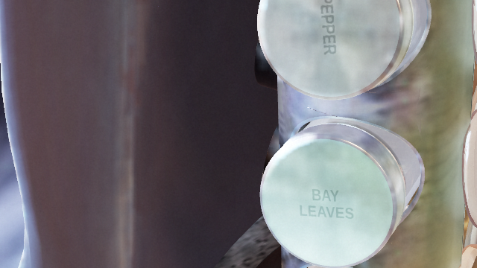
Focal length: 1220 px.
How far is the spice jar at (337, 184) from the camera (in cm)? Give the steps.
Actual span ≈ 4.8 cm
Endpoints: (298, 259), (369, 125)
Span in pixels = sqrt((369 - 298)^2 + (259 - 125)^2) = 152 px
Distance = focal length * actual span / span in pixels = 1220 * 4.8 / 152 = 38.5 cm
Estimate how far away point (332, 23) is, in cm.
35.4
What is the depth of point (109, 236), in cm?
45.5
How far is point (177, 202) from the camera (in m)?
0.563
